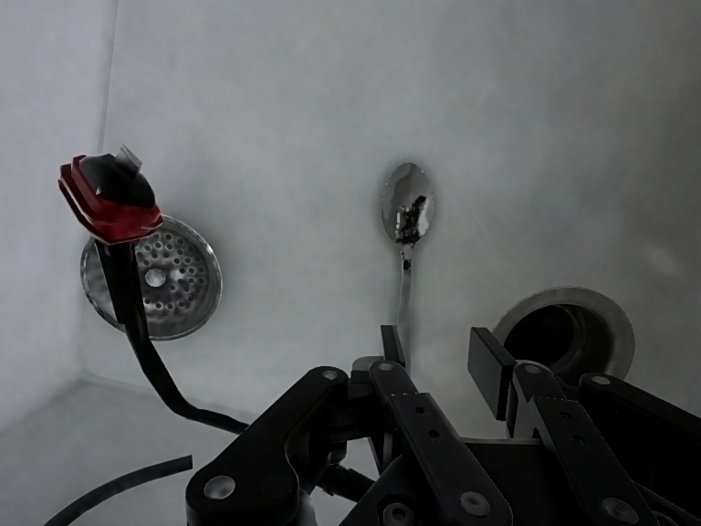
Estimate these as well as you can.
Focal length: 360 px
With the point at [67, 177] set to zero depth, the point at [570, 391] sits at 4.9 centimeters.
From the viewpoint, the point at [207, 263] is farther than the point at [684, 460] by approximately 13.4 centimeters.
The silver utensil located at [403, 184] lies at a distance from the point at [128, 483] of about 20.5 centimeters.
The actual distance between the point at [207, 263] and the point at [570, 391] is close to 19.8 centimeters.
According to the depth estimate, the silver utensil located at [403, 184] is 23.9 centimeters from the camera.
